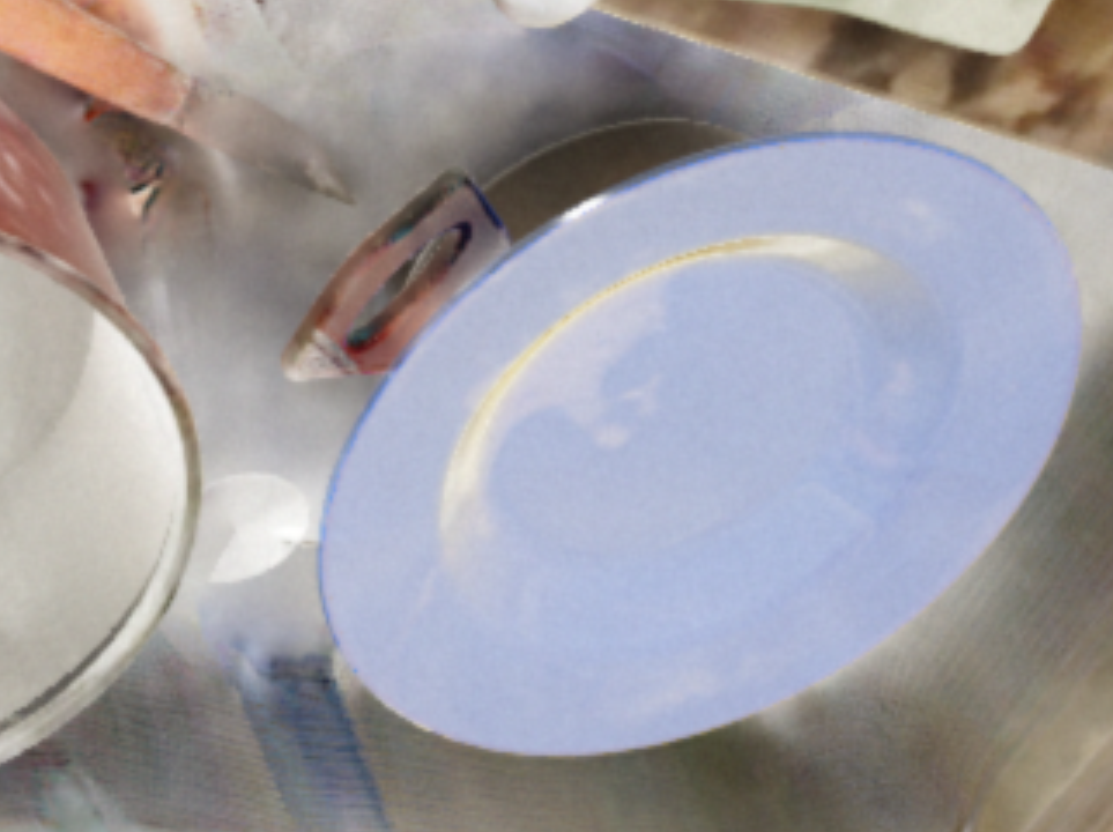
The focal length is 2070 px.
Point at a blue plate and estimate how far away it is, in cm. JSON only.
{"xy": [844, 372], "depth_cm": 61.6}
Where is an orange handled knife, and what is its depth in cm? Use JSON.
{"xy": [223, 116], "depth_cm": 55.4}
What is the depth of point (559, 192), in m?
0.57
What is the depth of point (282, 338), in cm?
61.8
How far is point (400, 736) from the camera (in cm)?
70.5
